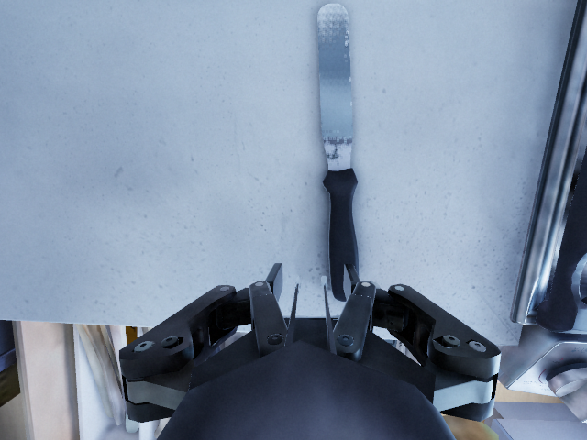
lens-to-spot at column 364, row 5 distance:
7.8 inches
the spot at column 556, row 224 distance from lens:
7.9 inches
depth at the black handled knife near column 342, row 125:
8.2 inches
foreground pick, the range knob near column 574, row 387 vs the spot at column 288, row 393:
The spot at column 288, row 393
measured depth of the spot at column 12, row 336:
15.3 inches
